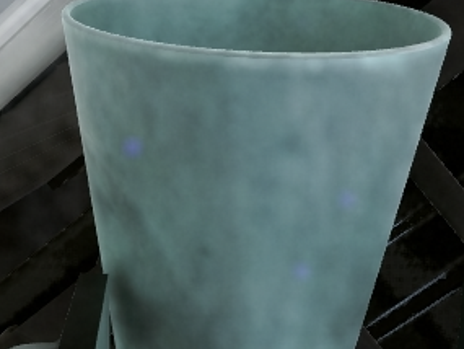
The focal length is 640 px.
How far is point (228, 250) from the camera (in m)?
0.128
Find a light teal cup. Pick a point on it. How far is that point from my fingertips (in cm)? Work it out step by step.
Where the fingertips would meet: at (276, 288), depth ≈ 16.7 cm
Light teal cup: at (217, 176), depth ≈ 12.2 cm
Forward = object depth − fingertip depth = 12.2 − 16.7 = -4.5 cm
Right of the fingertips ≈ -1.8 cm
Down from the fingertips ≈ -3.5 cm
Total distance = √(forward² + right² + down²) = √((-4.5)² + (-1.8)² + (-3.5)²) = 6.0 cm
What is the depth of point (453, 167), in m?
0.224
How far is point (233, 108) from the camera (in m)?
0.115
